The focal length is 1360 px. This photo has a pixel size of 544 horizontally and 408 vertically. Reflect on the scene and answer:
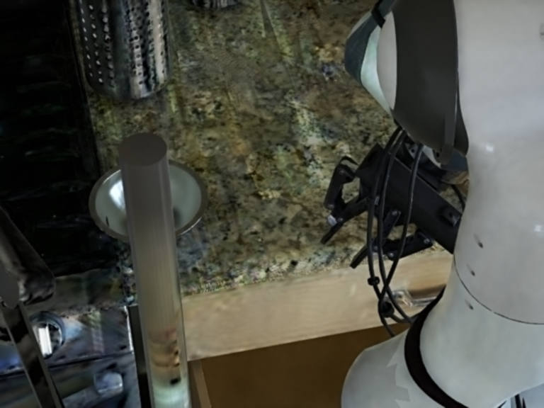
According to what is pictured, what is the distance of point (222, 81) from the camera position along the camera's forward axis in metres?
1.840

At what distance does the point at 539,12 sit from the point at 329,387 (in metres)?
1.220

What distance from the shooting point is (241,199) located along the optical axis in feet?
5.526

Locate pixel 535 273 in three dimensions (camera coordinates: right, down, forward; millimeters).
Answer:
(174, 46, 901)

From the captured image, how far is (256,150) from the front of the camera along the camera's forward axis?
68.70 inches

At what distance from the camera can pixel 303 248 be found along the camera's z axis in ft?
5.335

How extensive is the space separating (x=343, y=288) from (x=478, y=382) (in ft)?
2.237

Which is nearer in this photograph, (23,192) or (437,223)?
(437,223)

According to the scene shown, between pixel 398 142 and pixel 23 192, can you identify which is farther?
pixel 23 192

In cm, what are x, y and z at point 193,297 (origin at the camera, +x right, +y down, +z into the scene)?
(-9.4, 11.3, 163.9)

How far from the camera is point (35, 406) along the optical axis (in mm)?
1612

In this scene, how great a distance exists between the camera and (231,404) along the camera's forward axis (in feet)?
6.599

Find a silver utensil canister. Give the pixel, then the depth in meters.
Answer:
(152, 27), 1.743 meters

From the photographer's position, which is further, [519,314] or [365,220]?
[365,220]

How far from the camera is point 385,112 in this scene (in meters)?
1.792

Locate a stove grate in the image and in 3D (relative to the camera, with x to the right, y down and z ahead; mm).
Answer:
(85, 180), at (-230, -28, 1680)

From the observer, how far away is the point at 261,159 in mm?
1734

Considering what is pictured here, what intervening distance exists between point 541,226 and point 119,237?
0.780m

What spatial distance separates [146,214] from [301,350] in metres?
1.191
